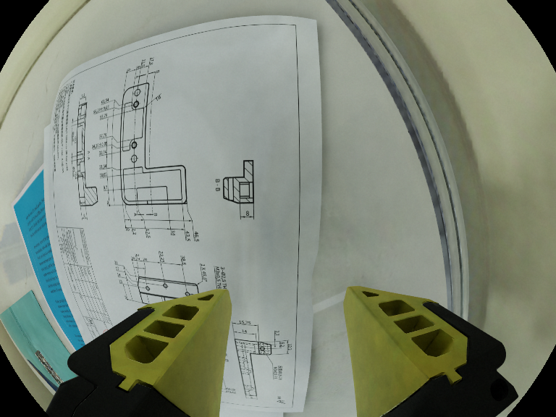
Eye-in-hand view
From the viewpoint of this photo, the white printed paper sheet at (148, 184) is 10 cm away.
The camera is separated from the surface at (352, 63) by 10 cm.
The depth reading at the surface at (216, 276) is 11 cm.
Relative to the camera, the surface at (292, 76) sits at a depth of 10 cm.
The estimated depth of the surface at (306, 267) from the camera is 11 cm.
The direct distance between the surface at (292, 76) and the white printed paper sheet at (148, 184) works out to 10 cm.
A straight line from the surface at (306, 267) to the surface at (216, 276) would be 5 cm long.
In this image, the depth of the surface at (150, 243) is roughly 11 cm.
